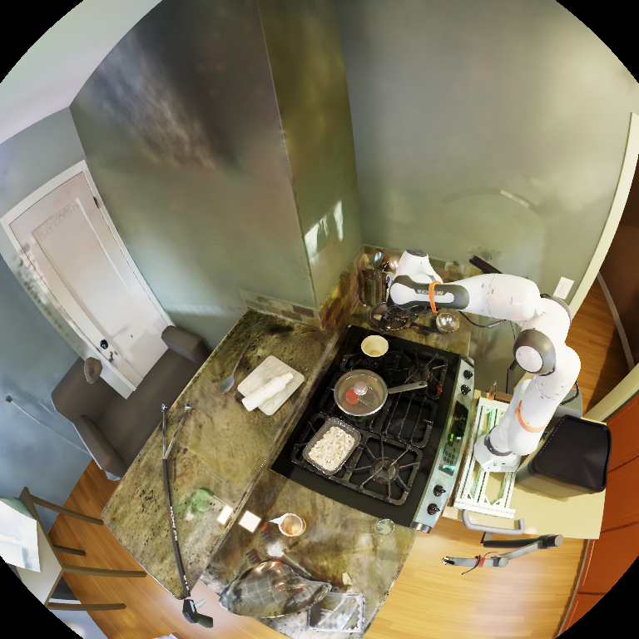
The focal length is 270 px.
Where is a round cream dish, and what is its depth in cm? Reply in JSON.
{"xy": [373, 344], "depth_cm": 118.6}
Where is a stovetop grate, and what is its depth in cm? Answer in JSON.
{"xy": [391, 385], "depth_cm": 108.7}
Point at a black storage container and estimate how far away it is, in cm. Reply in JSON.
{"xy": [564, 457], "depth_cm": 61.6}
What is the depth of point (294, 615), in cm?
52.1
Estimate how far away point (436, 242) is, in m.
1.17
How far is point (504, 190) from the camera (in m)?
0.83
